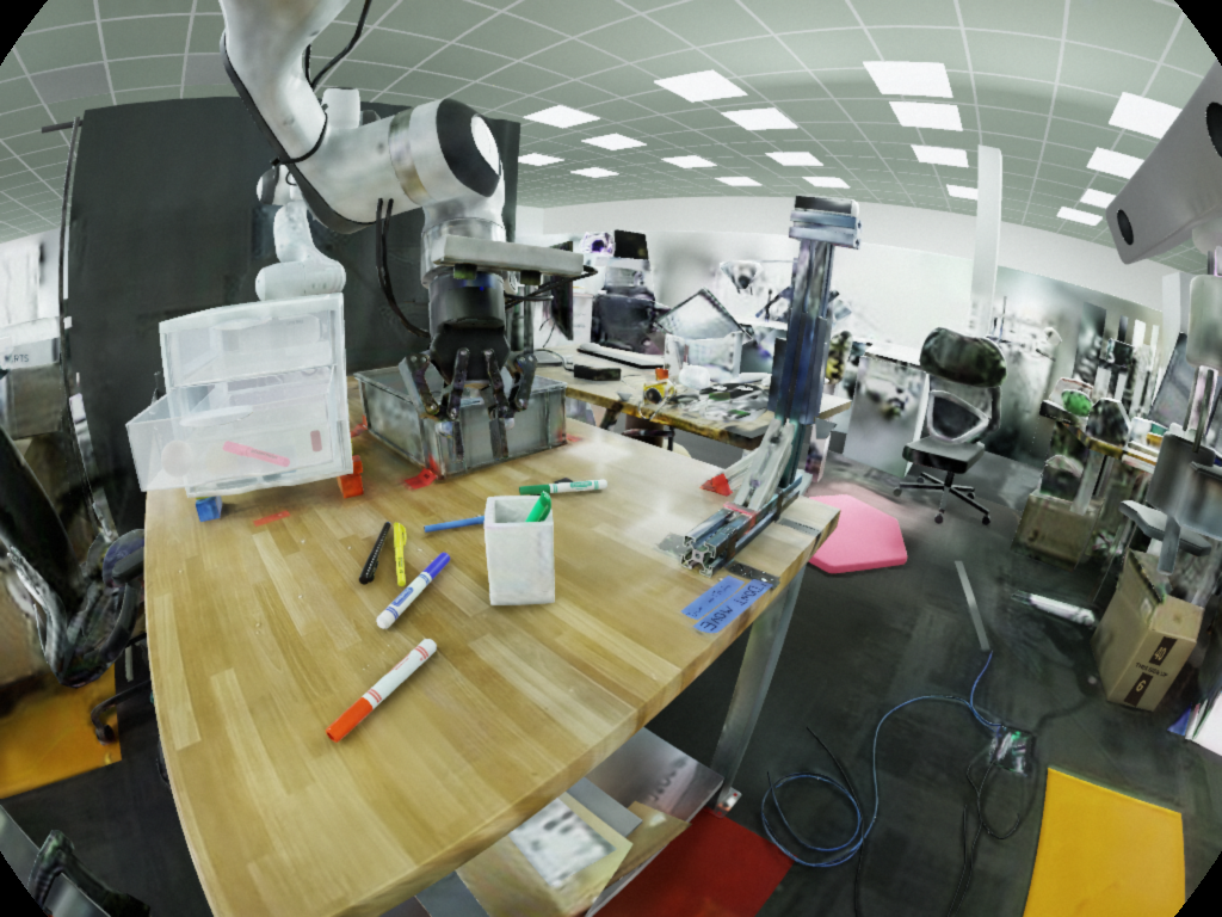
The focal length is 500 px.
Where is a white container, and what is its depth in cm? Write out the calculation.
Pixel: (523, 562)
Endpoints: (518, 495), (520, 605)
Apparent span = √((520 - 518)² + (605 - 495)²) = 110 px
Actual span ≈ 11.7 cm
Distance from the camera = focal length × actual span / apparent span = 500 × 11.7 / 110 = 53.2 cm
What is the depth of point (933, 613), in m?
1.620
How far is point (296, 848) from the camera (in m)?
0.214
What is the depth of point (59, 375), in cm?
83.1
